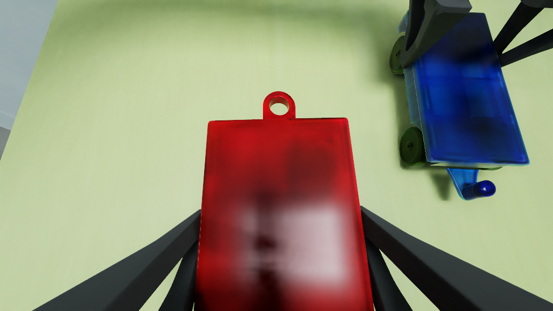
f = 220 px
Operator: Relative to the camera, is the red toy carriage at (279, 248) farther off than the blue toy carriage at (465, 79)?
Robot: No
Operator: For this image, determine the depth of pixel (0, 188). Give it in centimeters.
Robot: Around 20.1 centimeters.
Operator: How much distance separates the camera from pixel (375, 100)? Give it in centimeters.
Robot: About 23.3 centimeters.
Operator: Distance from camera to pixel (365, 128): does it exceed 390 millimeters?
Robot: No
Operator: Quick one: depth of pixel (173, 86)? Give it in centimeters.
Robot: Depth: 23.6 centimeters.
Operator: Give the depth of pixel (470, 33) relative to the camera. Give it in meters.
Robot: Roughly 0.206 meters from the viewpoint.
